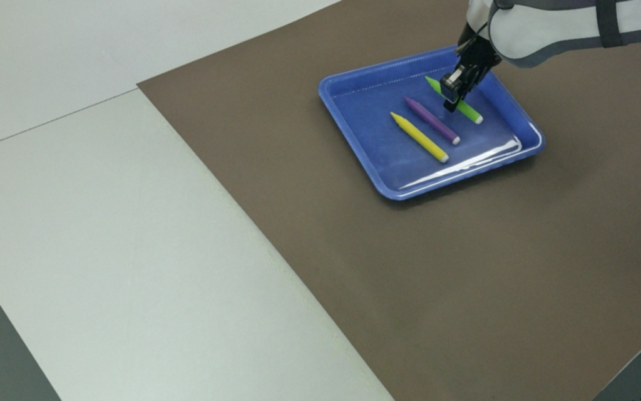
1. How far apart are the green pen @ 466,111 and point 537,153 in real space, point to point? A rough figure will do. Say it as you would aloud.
Fifteen centimetres.
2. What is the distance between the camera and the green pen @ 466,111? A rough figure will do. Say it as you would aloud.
Ninety-nine centimetres.
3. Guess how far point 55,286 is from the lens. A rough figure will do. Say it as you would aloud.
Seventy-six centimetres.
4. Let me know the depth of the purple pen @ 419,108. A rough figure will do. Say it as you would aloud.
One hundred one centimetres.
